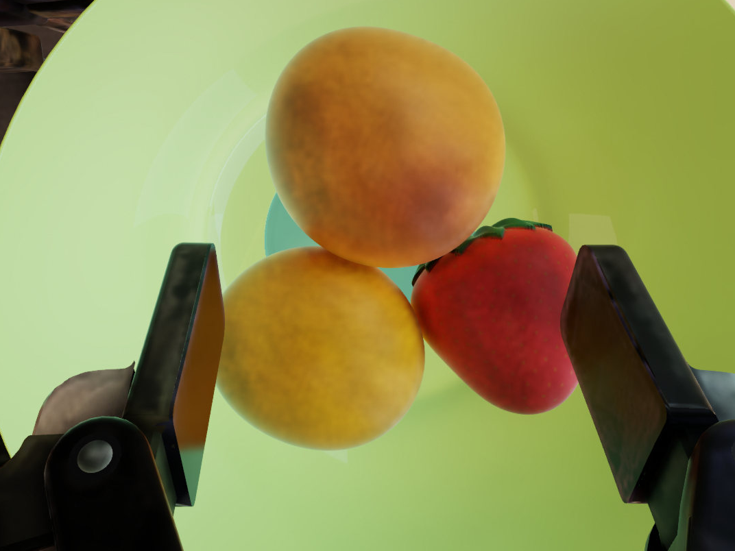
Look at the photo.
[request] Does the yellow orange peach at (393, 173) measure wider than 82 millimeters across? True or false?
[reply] False
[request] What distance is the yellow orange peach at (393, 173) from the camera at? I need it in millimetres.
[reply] About 138 millimeters from the camera.
